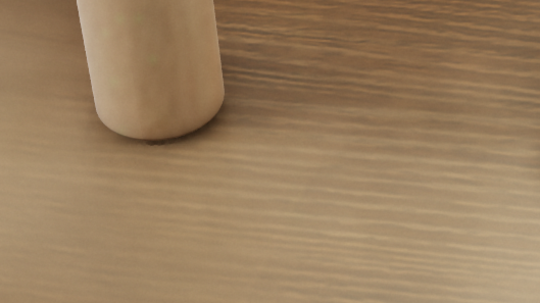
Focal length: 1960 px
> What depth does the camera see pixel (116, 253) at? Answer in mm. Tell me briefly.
The camera sees pixel (116, 253) at a depth of 409 mm.
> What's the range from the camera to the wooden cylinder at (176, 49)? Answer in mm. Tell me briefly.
The wooden cylinder at (176, 49) lies at roughly 420 mm from the camera.
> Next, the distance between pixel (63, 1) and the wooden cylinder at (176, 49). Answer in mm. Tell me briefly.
distance from pixel (63, 1) to the wooden cylinder at (176, 49) is roughly 68 mm
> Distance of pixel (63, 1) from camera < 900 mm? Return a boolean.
true
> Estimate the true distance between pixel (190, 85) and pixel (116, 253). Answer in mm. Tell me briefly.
The vector from pixel (190, 85) to pixel (116, 253) has a length of 43 mm.
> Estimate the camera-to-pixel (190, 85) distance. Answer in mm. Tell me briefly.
Looking through the camera, pixel (190, 85) is about 428 mm away.
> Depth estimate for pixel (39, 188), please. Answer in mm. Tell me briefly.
Looking through the camera, pixel (39, 188) is about 427 mm away.
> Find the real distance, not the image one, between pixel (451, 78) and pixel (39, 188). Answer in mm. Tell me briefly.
A straight line from pixel (451, 78) to pixel (39, 188) would be 96 mm long.
